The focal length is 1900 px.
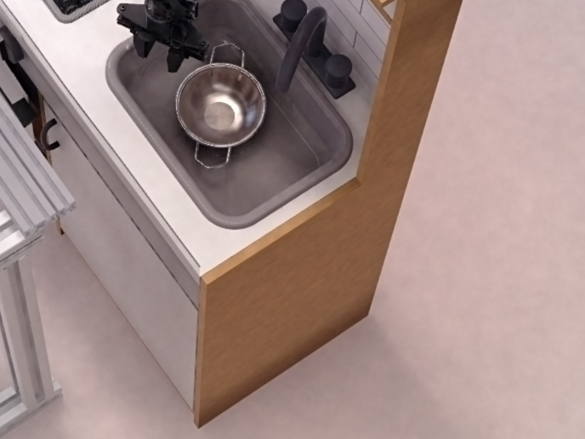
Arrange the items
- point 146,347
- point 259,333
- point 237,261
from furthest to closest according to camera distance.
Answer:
1. point 146,347
2. point 259,333
3. point 237,261

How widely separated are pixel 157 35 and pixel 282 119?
8.06 inches

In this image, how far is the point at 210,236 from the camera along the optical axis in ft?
6.319

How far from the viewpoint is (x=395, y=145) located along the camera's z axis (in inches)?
75.46

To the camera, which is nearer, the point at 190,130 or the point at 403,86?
the point at 403,86

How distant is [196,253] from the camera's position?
191.9cm

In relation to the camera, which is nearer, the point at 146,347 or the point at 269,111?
the point at 269,111

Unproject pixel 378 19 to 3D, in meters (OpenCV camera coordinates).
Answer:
(0.085, -0.197, 1.873)

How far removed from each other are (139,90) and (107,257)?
30.8 centimetres

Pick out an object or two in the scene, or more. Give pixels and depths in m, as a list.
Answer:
- silver pan (231, 113): 2.038 m

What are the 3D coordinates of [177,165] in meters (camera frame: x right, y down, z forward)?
(-0.118, -0.055, 1.946)

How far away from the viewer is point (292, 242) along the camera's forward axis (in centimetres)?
197.2

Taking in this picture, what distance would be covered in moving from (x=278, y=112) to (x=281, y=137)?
29mm

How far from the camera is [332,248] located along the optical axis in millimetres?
2087

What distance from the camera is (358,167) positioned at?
6.352 feet

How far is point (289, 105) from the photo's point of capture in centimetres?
204.1

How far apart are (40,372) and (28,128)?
0.293 meters

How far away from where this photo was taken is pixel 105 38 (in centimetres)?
200.3
